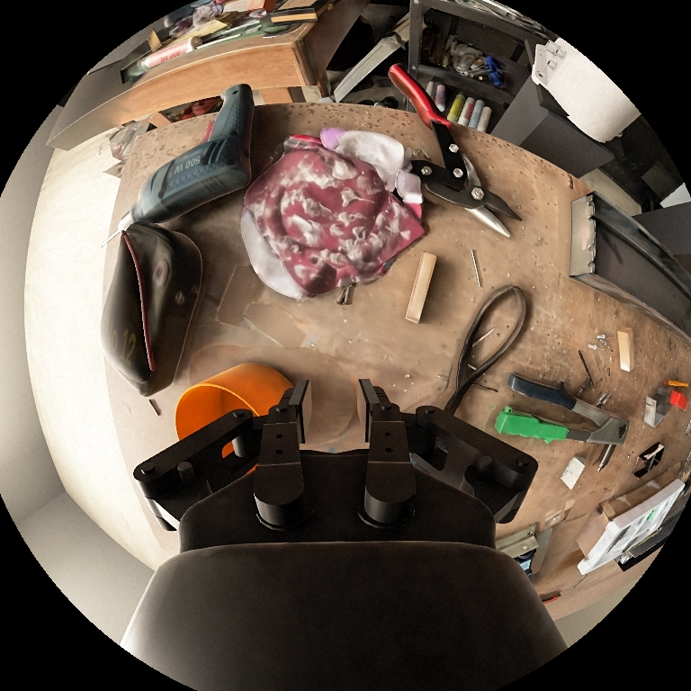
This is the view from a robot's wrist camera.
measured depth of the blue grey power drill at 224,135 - 195 millimetres
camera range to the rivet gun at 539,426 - 227 millimetres
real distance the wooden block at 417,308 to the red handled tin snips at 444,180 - 131 millimetres
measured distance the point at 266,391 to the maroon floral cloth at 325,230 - 158 millimetres
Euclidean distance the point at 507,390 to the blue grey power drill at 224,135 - 424 millimetres
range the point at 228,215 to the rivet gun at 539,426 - 431 millimetres
